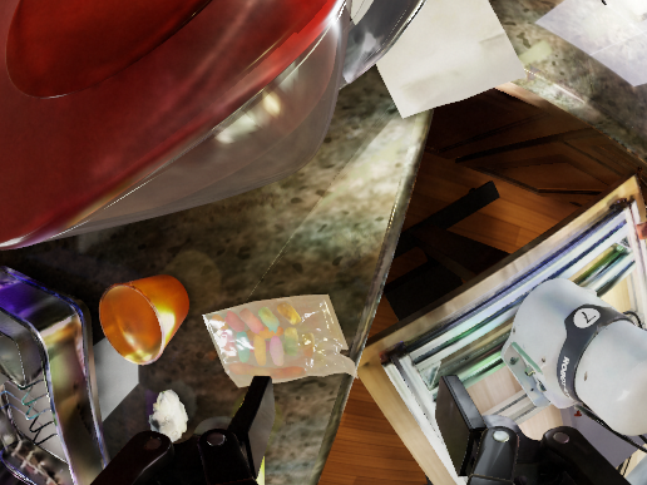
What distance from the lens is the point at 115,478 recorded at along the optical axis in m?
0.060

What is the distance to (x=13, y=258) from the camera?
36.2cm

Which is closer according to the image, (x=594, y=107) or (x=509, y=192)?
(x=594, y=107)

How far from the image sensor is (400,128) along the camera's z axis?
32.0 centimetres

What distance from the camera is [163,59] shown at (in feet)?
0.236

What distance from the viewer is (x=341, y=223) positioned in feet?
1.108

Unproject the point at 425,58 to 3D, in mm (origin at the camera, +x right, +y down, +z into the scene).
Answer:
(103, -193, 305)

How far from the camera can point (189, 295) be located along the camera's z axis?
0.356 m

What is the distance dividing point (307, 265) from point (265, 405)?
23.7 centimetres

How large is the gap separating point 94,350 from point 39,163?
415 mm

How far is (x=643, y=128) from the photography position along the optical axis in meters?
0.299

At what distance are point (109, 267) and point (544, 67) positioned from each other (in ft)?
1.865

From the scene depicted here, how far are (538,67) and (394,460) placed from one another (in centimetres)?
172.3

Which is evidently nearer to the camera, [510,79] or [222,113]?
[222,113]

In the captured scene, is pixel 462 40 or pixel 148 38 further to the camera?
pixel 462 40

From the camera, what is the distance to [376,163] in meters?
0.327

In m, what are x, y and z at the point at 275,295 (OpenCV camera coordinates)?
(-0.051, 0.055, 0.352)
